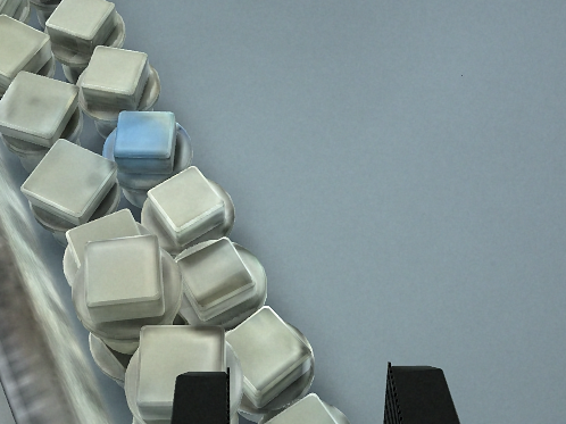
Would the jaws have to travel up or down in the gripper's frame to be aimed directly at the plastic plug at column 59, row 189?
In the gripper frame, the vertical direction toward the plastic plug at column 59, row 189 is down.

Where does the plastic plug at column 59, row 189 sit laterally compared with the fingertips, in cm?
6.1 centimeters to the left to line up with the plastic plug at column 59, row 189.

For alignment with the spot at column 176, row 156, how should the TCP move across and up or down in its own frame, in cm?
To center the spot at column 176, row 156 on the tool axis, the gripper moves 3.0 centimeters to the left and 2.3 centimeters down.

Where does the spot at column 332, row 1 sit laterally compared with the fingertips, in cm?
2.2 centimeters to the right to line up with the spot at column 332, row 1.

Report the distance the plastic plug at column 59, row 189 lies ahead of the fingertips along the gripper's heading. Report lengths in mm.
120 millimeters or so.

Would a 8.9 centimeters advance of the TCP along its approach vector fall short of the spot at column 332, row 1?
yes

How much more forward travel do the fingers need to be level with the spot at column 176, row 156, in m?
About 0.137 meters, forward only.

